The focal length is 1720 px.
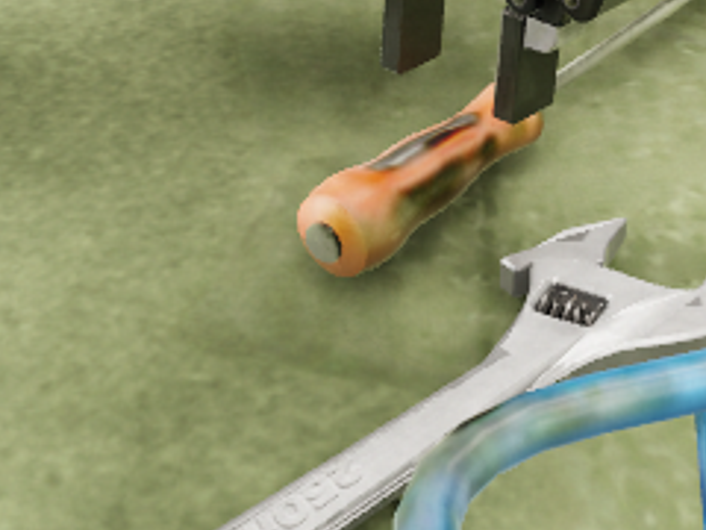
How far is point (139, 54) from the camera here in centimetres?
66.7

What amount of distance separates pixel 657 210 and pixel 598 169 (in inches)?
1.20

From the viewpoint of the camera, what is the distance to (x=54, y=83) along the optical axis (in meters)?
0.651

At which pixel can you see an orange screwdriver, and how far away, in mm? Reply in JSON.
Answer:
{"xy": [413, 178], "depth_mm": 548}

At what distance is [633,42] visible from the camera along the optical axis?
2.180 feet

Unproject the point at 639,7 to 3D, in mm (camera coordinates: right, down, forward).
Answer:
(116, -104, 687)

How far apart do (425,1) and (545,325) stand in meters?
0.116

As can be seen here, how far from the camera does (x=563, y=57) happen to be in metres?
0.657

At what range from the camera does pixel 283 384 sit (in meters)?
0.510

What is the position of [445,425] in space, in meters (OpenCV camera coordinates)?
(0.026, 0.044, 0.477)

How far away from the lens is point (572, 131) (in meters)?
0.615

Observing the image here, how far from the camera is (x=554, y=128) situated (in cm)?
61.7

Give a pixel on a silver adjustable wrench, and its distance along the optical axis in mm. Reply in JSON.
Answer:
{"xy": [566, 284], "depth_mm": 523}

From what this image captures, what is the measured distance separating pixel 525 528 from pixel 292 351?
99 mm

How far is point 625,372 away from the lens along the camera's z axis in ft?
0.870

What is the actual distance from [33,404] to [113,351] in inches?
1.22
